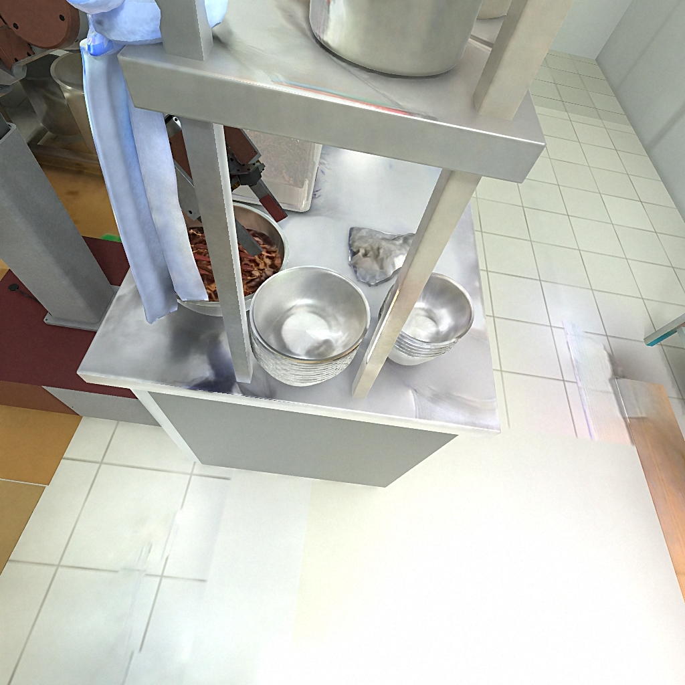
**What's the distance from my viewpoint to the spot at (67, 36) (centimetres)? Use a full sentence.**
Along the camera's viewing axis, the spot at (67, 36) is 35.4 cm out.

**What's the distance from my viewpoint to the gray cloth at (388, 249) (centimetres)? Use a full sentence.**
From the lens, the gray cloth at (388, 249) is about 77.9 cm away.

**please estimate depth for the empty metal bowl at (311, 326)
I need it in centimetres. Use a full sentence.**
The distance from the camera to the empty metal bowl at (311, 326) is 59.0 cm.

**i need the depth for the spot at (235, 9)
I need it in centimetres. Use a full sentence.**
The z-distance from the camera to the spot at (235, 9) is 26.3 cm.

